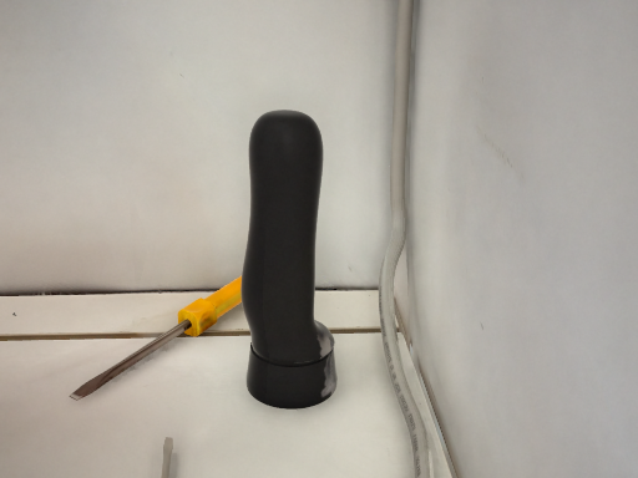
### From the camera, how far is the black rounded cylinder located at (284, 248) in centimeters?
36.7

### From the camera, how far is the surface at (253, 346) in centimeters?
40.0

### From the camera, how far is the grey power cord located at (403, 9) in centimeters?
43.6

